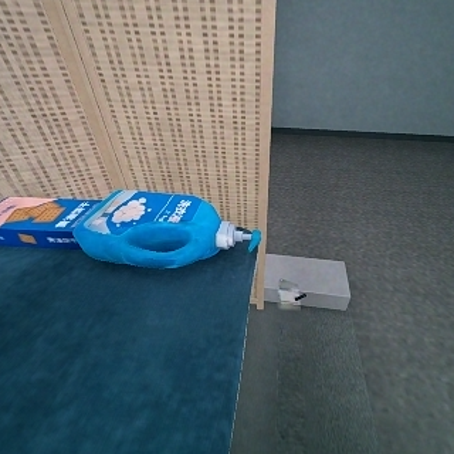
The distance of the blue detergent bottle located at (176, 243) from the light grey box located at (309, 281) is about 37 inches.
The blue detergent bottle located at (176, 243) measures 8 inches across.
